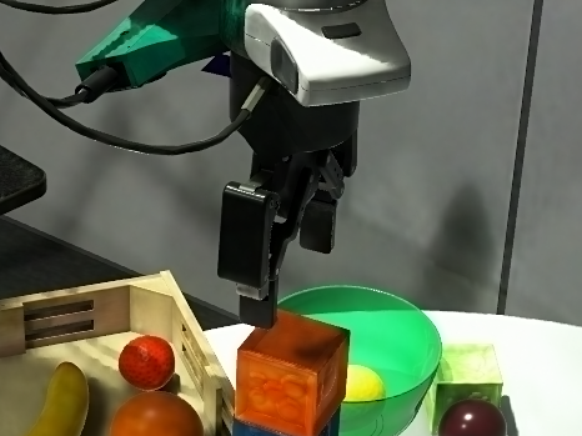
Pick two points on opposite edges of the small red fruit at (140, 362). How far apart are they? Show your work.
Actual span ≈ 4.5 cm
Edges: (118, 362), (174, 362)
Apparent span = 174 − 118 = 56 px
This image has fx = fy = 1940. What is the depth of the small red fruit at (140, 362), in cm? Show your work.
Depth = focal length × actual span ÷ apparent span = 1940 × 4.5 ÷ 56 = 155.9 cm
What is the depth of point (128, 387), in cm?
158.0
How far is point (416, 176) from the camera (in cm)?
260.6
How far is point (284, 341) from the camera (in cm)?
120.5
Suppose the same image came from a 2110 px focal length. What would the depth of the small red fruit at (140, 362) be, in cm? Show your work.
Depth = focal length × actual span ÷ apparent span = 2110 × 4.5 ÷ 56 = 169.6 cm
